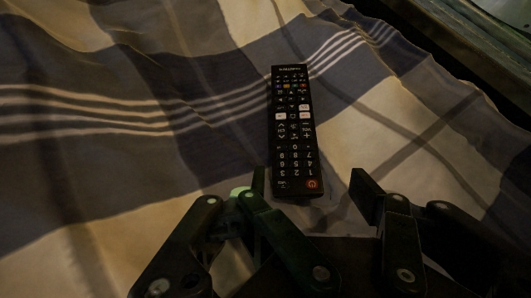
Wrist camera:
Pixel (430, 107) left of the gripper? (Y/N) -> N.
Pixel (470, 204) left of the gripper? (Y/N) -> N.
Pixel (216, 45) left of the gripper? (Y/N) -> Y.
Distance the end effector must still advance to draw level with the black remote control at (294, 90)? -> 10.1 cm.
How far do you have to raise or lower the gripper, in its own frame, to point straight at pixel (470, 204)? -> Down by 4.0 cm.
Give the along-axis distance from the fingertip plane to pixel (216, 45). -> 16.3 cm.
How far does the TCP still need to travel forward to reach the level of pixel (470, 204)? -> 2.4 cm.
